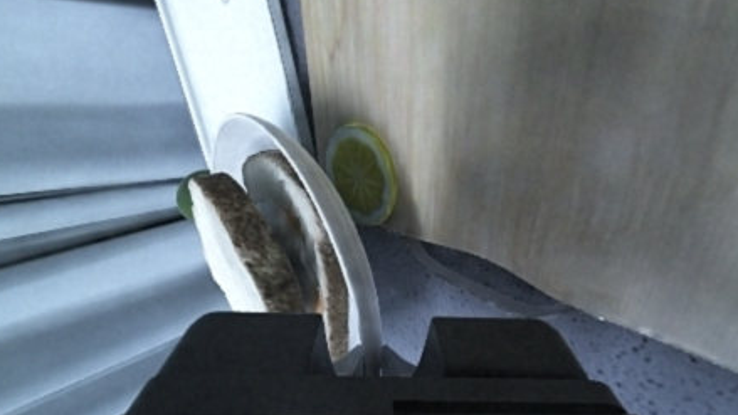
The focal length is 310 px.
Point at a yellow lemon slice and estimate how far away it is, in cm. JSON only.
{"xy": [367, 162], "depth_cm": 16.7}
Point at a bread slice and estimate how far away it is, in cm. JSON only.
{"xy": [234, 246], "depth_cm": 13.8}
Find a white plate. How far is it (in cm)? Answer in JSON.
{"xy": [244, 138], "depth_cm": 19.8}
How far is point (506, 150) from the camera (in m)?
0.115
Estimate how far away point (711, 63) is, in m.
0.073
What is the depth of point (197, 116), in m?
0.403
